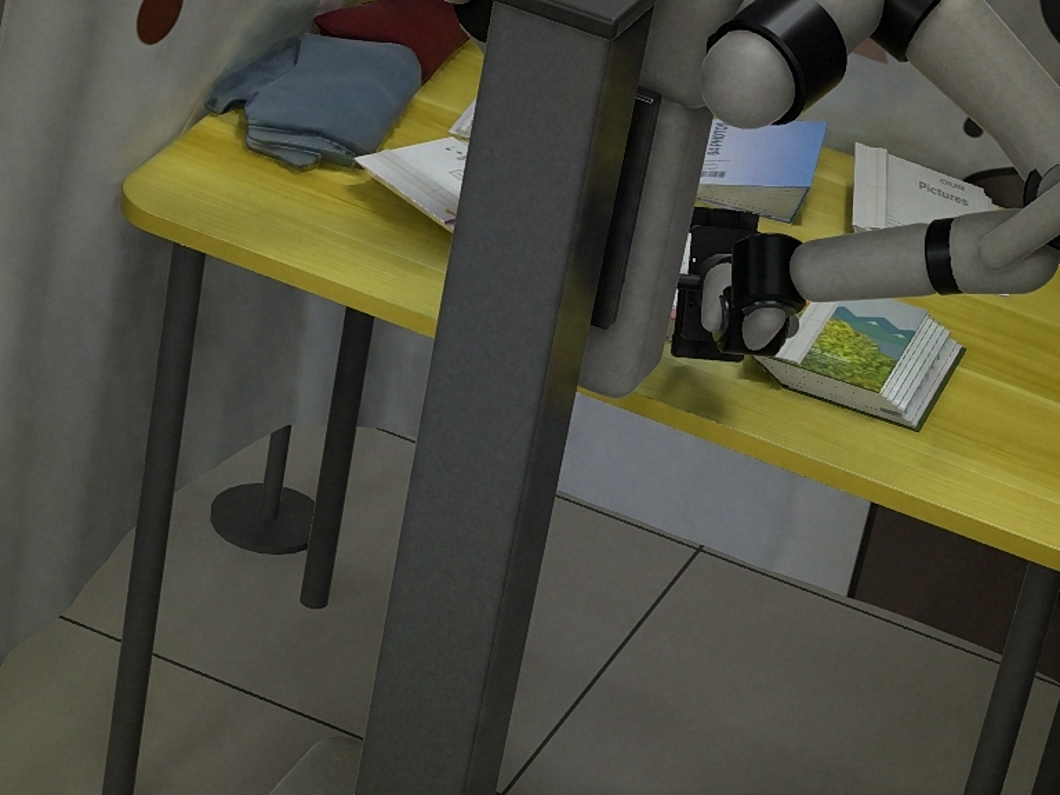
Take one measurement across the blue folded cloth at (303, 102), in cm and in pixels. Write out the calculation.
Actual span: about 19.4 cm
Endpoints: (209, 91), (401, 114)
Apparent span = sqrt((401 - 209)^2 + (114 - 91)^2) = 193 px
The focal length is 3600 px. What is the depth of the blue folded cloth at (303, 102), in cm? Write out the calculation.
Depth = focal length * actual span / apparent span = 3600 * 19.4 / 193 = 361.9 cm
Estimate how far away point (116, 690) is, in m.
3.738
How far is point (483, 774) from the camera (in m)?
3.211
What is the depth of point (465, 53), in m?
3.814
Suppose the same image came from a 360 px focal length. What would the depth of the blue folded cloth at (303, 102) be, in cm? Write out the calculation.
Depth = focal length * actual span / apparent span = 360 * 19.4 / 193 = 36.2 cm
